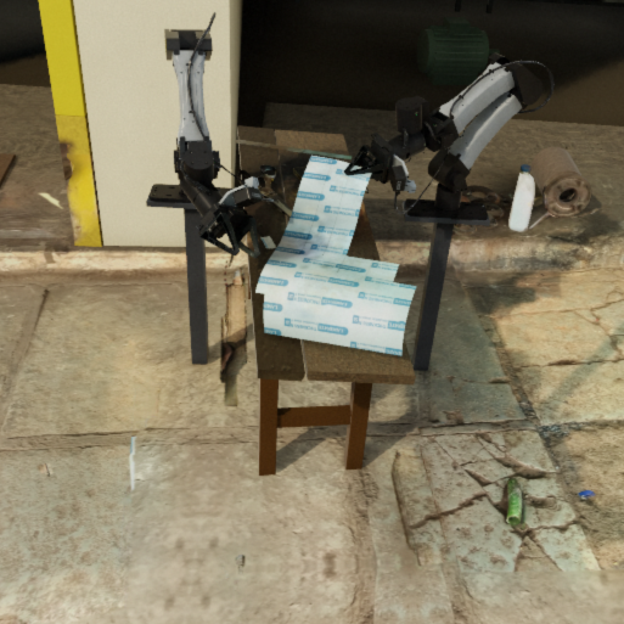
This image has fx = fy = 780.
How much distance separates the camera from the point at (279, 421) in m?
1.79 meters
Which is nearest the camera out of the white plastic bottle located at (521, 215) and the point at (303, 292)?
the point at (303, 292)
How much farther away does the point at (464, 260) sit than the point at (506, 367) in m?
0.37 meters
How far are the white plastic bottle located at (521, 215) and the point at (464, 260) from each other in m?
0.24 meters
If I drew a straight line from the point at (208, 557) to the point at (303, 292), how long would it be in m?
0.64 meters
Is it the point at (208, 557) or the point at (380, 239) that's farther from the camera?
the point at (380, 239)
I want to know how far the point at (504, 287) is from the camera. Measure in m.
2.55 meters
